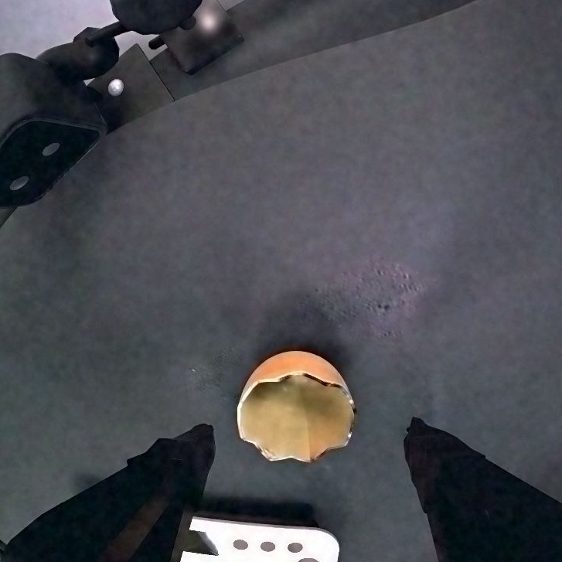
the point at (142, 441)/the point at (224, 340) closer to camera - The point at (224, 340).
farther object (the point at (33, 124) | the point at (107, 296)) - The point at (107, 296).
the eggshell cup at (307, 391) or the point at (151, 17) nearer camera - The point at (151, 17).
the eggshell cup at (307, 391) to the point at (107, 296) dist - 3.7 in.
